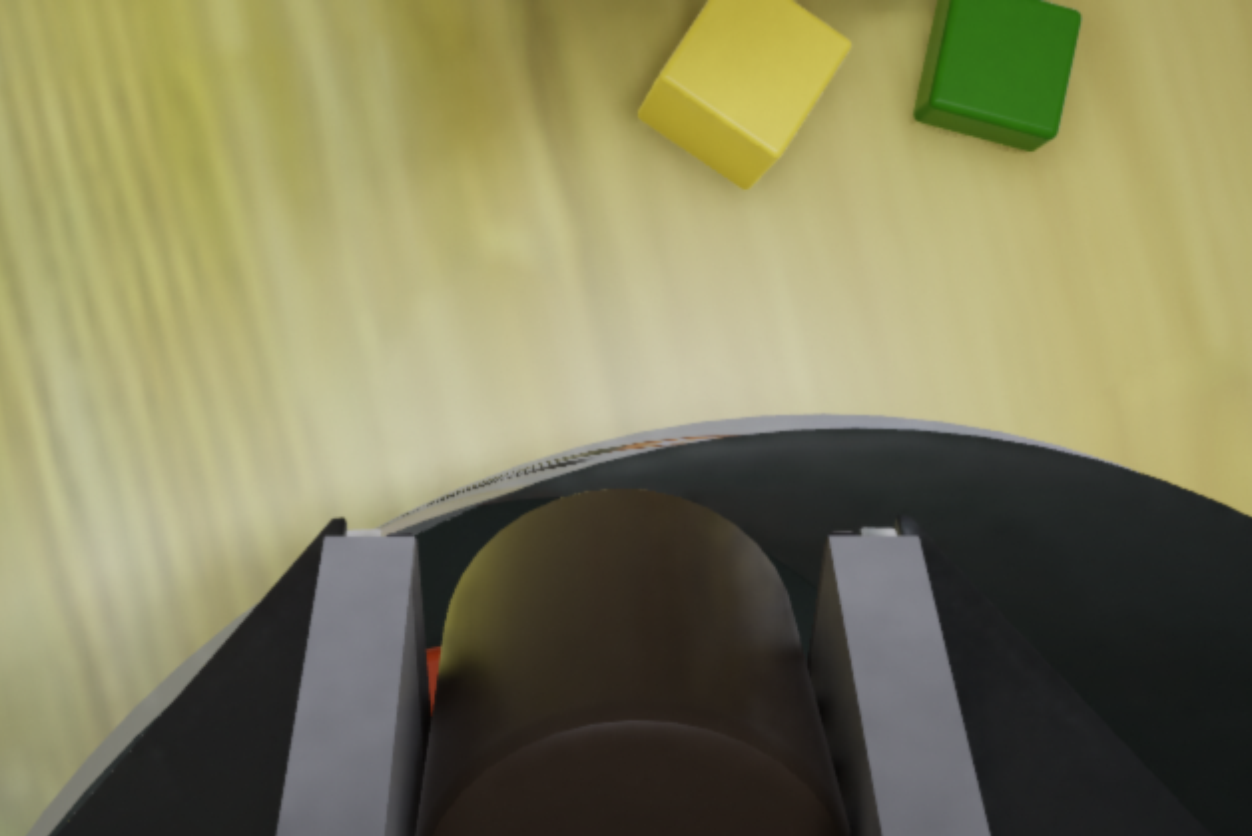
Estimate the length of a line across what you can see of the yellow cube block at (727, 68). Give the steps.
Physical size ≈ 3.1 cm
Edge pixels: (684, 39), (805, 120)
Apparent size = √((805 − 684)² + (120 − 39)²) = 146 px
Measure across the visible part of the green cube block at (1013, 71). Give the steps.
Physical size ≈ 3.3 cm
Edge pixels: (925, 52), (1068, 83)
Apparent size = √((1068 − 925)² + (83 − 52)²) = 146 px
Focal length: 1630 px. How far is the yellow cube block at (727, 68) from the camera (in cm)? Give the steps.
Distance = focal length × physical size ÷ apparent size = 1630 × 3.1 ÷ 146 = 34.6 cm
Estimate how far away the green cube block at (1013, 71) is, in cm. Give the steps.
Distance = focal length × physical size ÷ apparent size = 1630 × 3.3 ÷ 146 = 36.8 cm
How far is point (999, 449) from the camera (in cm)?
15.8
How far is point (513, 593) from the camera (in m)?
0.114
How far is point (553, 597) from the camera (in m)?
0.110
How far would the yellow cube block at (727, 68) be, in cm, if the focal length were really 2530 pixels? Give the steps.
Distance = focal length × physical size ÷ apparent size = 2530 × 3.1 ÷ 146 = 53.7 cm
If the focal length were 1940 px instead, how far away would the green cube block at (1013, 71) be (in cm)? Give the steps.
Distance = focal length × physical size ÷ apparent size = 1940 × 3.3 ÷ 146 = 43.8 cm
